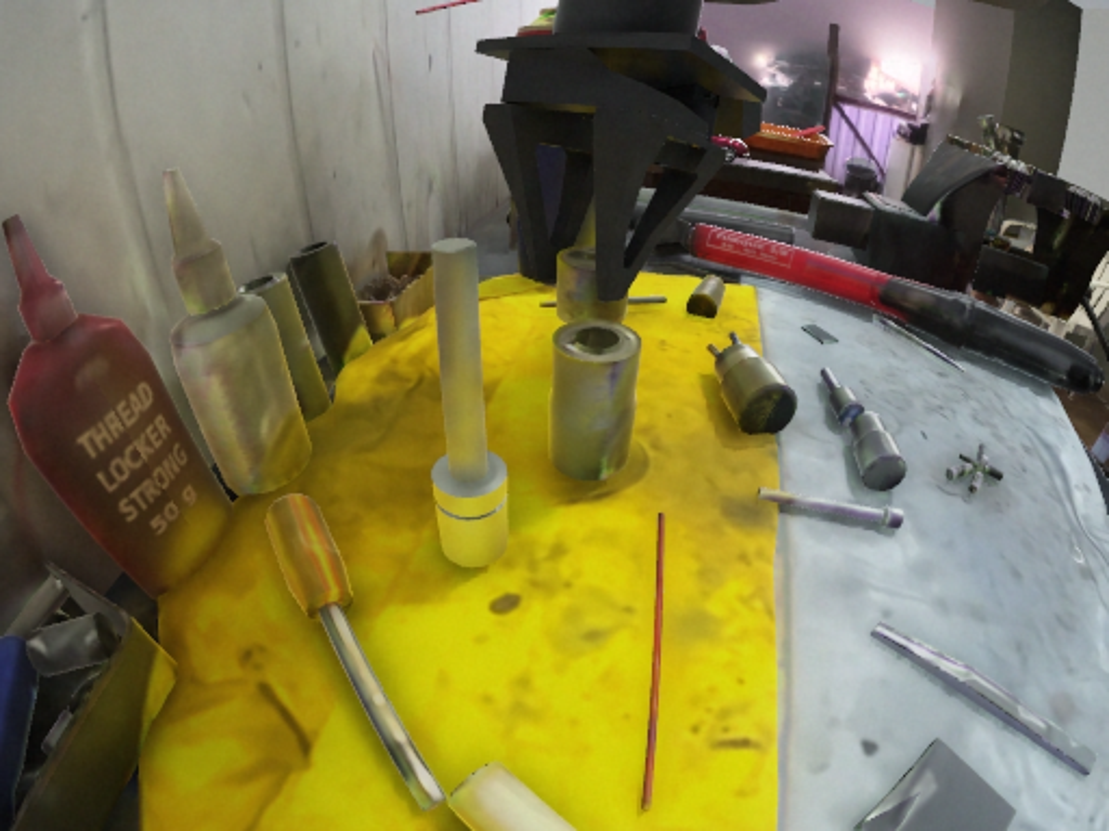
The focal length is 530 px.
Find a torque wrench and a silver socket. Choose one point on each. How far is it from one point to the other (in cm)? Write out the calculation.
Torque wrench: at (1045, 347), depth ≈ 25.3 cm
Silver socket: at (588, 375), depth ≈ 16.8 cm
Gap in the image plane ≈ 33.0 cm
Depth gap = 25.3 - 16.8 = 8.5 cm
Distance = sqrt(gap in the image plane^2 + depth gap^2) = sqrt(33.0^2 + 8.5^2) = 34.1 cm
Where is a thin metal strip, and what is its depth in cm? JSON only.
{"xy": [1032, 728], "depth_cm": 9.8}
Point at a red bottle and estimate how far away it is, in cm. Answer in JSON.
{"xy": [122, 490], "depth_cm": 12.8}
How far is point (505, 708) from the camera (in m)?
0.129
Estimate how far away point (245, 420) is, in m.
0.173
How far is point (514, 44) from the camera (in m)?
0.170
